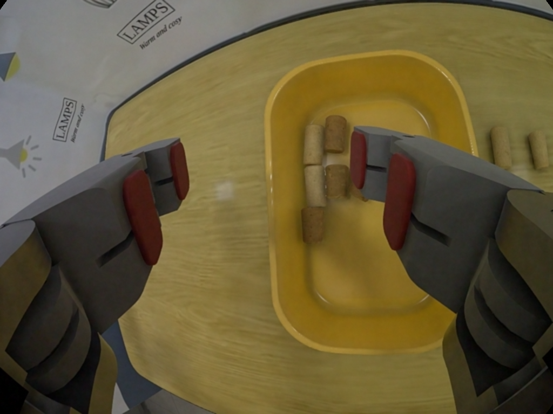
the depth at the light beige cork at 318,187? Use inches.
8.4 in.
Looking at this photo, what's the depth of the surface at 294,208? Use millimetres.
217 mm.
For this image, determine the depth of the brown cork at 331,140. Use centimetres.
20.7 cm.
